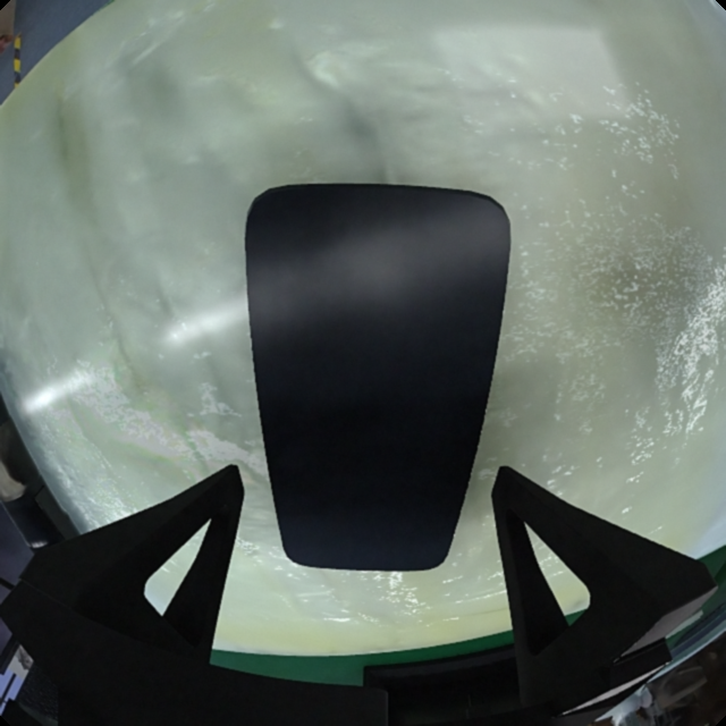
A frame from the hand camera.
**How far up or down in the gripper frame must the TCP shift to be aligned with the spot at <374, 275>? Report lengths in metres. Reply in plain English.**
The up/down offset of the spot at <374, 275> from the tool axis, in the gripper's own frame, is 0.067 metres up.

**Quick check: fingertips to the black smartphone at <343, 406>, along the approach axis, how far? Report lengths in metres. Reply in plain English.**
The axial distance from the jaws to the black smartphone at <343, 406> is 0.008 metres.

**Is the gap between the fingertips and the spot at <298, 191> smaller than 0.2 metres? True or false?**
true

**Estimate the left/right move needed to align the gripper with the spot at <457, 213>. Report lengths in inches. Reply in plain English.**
The side offset from the fingertips to the spot at <457, 213> works out to 0.9 inches right.

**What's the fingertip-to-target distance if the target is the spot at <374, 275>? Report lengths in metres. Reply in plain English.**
From the fingertips, the distance to the spot at <374, 275> comes to 0.067 metres.

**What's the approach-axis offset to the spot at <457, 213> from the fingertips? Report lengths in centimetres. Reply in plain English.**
The approach-axis offset between the TCP and the spot at <457, 213> is 1.0 centimetres.

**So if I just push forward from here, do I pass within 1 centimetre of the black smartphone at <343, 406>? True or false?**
false

